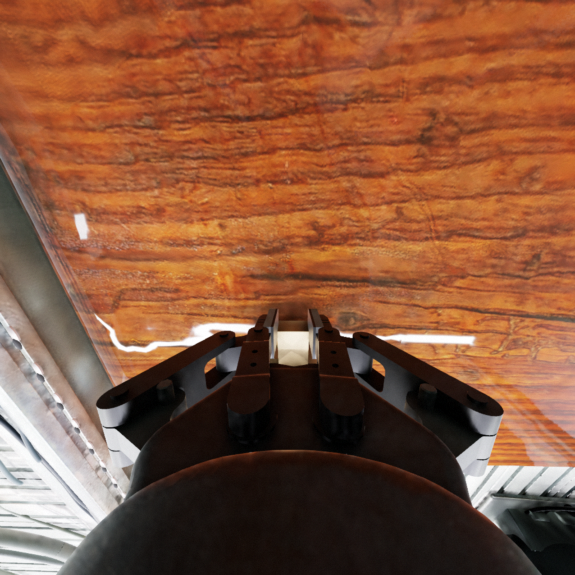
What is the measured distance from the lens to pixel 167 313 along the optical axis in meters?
0.214

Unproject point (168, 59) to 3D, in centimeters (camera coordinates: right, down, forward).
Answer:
(-8.2, -15.7, 13.4)

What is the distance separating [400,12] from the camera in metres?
0.123

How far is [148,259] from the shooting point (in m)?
0.191

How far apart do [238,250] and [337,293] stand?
0.108 metres

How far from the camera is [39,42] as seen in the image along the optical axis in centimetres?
13.0

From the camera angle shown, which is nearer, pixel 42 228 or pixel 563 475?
pixel 42 228

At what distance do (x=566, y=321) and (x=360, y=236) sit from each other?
9.79 inches

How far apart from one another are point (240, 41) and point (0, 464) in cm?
44.6

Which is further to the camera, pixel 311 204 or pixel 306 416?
pixel 311 204

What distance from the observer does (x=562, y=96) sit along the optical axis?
13.7 centimetres

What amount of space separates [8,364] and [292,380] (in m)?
0.261

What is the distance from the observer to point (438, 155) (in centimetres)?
15.2

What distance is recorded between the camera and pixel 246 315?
21.5 cm

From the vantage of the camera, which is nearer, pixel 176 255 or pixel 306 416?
pixel 306 416

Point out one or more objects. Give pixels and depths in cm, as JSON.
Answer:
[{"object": "grey hose", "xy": [10, 538], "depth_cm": 23.1}]

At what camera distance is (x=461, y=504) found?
23mm

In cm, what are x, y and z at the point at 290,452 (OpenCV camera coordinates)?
(0.0, 2.1, 2.5)
